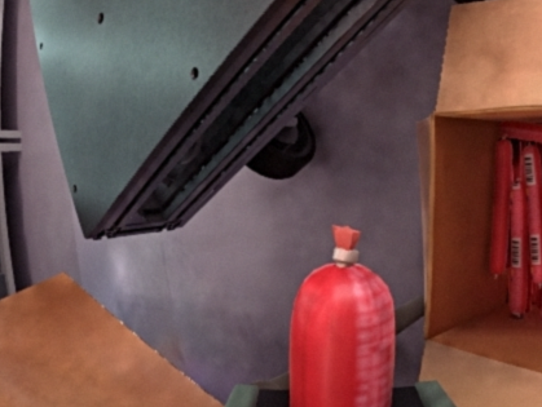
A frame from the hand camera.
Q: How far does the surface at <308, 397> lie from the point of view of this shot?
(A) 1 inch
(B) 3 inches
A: B
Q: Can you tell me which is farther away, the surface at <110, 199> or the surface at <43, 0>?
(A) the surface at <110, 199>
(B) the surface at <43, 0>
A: B
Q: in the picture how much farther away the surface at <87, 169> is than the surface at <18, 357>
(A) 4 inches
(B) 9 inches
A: B
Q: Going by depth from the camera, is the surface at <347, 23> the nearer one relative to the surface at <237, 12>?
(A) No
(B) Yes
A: A
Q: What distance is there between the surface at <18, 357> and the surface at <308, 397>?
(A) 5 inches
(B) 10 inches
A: B
